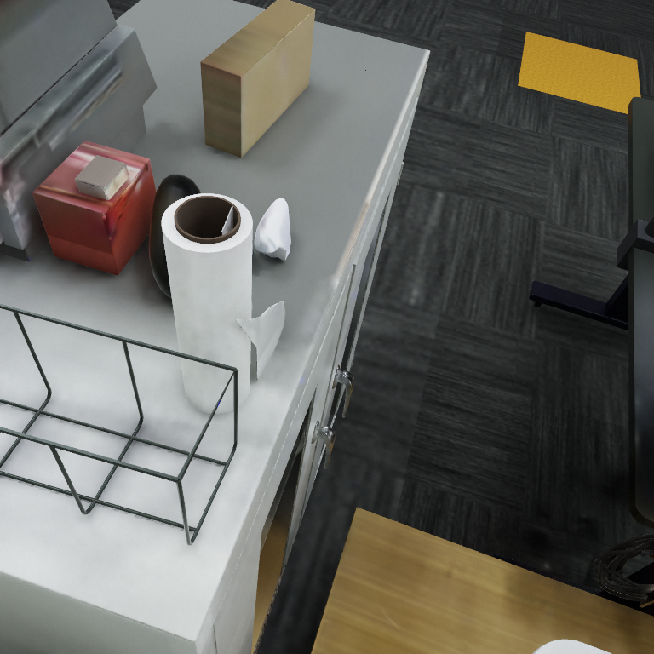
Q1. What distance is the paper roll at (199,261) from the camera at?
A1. 14.5 in

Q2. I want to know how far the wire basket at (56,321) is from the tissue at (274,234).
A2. 9.6 in

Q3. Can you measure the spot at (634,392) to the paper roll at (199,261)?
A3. 33.2 in

